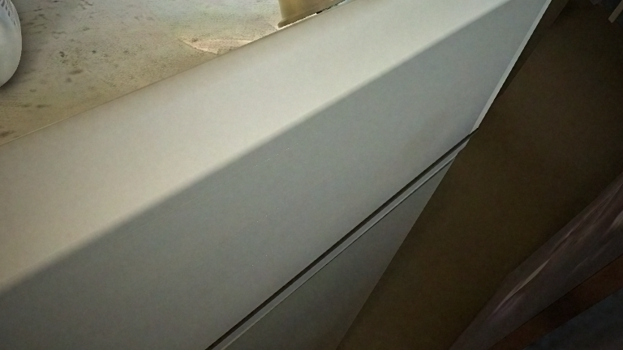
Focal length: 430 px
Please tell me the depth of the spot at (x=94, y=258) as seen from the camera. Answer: 114 millimetres
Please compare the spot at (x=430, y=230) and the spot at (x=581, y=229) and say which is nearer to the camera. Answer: the spot at (x=581, y=229)
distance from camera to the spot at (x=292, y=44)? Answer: 145 millimetres
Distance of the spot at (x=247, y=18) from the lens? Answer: 446 millimetres
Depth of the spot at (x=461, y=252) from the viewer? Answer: 1445 millimetres
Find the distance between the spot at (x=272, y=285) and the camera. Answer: 241 millimetres
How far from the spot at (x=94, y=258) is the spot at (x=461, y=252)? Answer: 1466 millimetres
